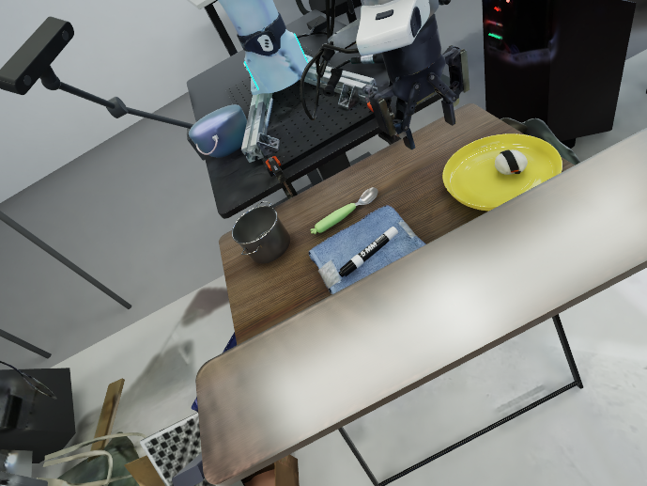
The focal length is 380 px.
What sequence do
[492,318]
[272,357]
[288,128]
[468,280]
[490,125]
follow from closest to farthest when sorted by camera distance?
[492,318] → [468,280] → [272,357] → [490,125] → [288,128]

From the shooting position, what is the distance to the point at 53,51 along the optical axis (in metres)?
0.675

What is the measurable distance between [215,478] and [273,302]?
0.318 metres

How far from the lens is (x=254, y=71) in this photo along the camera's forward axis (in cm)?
97.6

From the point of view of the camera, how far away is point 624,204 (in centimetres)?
39.5

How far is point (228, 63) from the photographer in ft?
4.959

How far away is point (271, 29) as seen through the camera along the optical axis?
90.0 cm

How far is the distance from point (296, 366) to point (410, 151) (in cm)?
53.8

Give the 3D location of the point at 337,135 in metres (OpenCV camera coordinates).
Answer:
(0.032, -0.240, 0.855)

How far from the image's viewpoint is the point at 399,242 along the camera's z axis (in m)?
0.611

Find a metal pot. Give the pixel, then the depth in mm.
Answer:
(273, 242), 704 mm

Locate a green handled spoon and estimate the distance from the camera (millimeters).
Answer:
(338,213), 719 millimeters

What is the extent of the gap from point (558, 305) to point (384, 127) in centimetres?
32.6

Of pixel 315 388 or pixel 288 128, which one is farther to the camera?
pixel 288 128

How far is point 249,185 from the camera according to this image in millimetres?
871

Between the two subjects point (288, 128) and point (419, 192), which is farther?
point (288, 128)

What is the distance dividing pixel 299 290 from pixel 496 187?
377 millimetres

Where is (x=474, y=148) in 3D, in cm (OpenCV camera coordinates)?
(28.3, -17.5, 70.8)

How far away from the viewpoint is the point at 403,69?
1.608 ft
